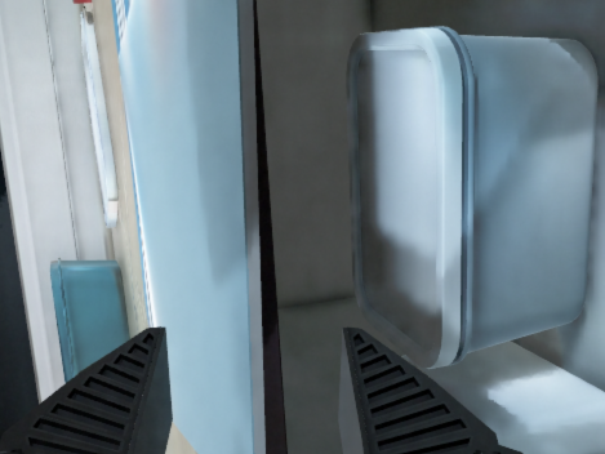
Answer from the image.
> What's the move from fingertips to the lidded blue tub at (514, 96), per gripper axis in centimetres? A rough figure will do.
9 right, 3 up, 12 forward
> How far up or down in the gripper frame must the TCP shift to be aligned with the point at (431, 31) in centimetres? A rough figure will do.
6 up
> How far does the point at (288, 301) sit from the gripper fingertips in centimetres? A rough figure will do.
33
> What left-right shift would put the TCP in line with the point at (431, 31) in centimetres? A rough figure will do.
6 right
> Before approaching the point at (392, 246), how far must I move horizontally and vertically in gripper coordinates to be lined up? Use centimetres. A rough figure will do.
6 right, 4 down
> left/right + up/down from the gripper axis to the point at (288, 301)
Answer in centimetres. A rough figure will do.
1 right, 15 down
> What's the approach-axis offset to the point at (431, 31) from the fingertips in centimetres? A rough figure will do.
13
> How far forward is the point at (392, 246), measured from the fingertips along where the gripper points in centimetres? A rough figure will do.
15
